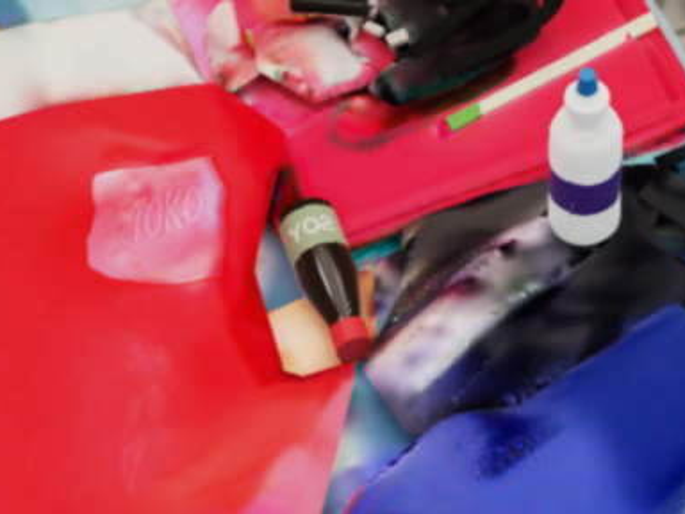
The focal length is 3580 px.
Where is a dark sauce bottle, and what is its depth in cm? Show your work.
Pixel: (309, 229)
Endpoints: (301, 290), (356, 270)
Size in the image = sqrt((356 - 301)^2 + (290 - 270)^2) = 59 px
Real size: about 4.9 cm
Depth = focal length * real size / size in the image = 3580 * 4.9 / 59 = 297.3 cm
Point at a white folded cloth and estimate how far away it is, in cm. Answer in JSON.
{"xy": [136, 40], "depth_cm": 313.8}
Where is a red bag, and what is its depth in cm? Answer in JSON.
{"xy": [27, 309], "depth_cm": 294.8}
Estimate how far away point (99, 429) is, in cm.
287.1
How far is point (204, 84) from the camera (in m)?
3.107
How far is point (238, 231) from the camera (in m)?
2.998
